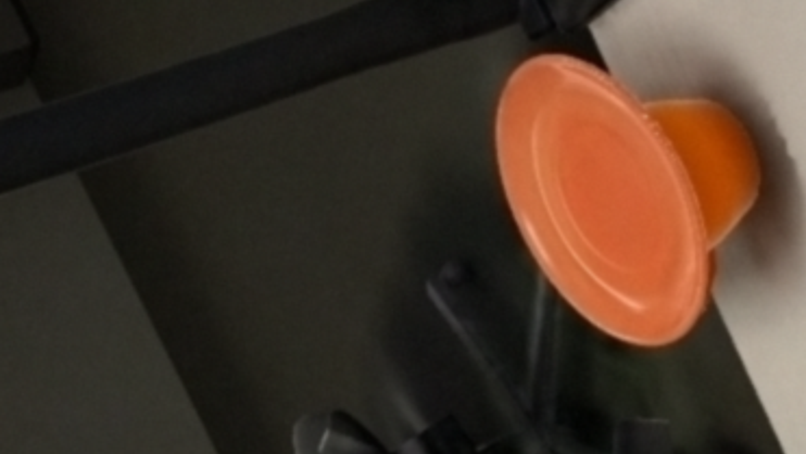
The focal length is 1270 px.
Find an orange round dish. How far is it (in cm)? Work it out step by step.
Pixel: (613, 253)
Opposite edges: (531, 58), (672, 341)
Size in the image = sqrt((672 - 531)**2 + (341 - 58)**2) = 316 px
Actual size ~ 9.7 cm
Depth = focal length * actual size / size in the image = 1270 * 9.7 / 316 = 39.0 cm
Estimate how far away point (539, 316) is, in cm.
197.4
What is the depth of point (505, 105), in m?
0.409
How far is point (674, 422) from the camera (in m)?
1.988
